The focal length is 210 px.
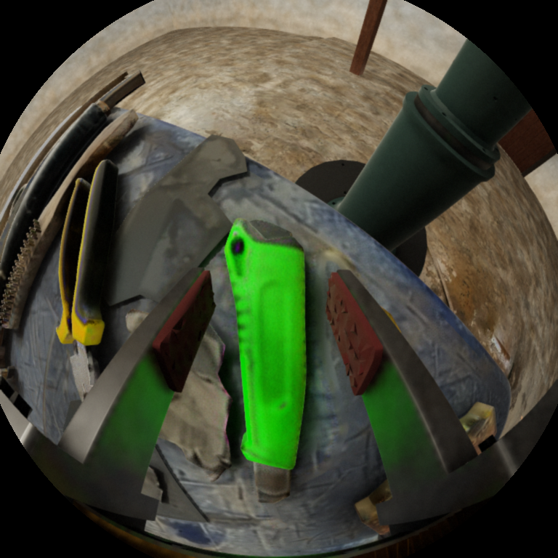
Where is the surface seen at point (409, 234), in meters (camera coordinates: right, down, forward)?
(0.239, -0.082, 0.330)

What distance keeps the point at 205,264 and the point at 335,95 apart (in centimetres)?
166.3

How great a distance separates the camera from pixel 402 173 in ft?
0.733

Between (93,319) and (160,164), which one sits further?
(160,164)

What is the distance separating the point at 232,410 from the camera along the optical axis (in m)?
0.092

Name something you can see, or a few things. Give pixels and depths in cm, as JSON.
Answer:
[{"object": "green utility knife", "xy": [273, 326], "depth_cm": 8.4}, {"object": "wooden wire brush", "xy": [48, 223], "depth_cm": 9.3}, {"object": "dark grey irregular sheet", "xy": [144, 254], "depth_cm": 10.3}]

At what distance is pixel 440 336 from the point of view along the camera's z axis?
0.333 ft

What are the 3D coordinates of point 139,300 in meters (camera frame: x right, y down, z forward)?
(-0.079, 0.012, 0.101)

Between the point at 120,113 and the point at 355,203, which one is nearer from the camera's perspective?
the point at 120,113

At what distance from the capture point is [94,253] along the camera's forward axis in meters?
0.087

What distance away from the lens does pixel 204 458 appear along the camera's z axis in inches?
3.09

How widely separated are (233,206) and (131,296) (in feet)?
0.256

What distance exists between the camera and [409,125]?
170 mm

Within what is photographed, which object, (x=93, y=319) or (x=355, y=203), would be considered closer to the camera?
(x=93, y=319)

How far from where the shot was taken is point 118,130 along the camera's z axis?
0.349ft

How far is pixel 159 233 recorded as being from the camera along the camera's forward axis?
0.106 meters

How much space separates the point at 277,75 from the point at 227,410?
192.9 centimetres

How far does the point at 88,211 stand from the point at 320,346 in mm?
163
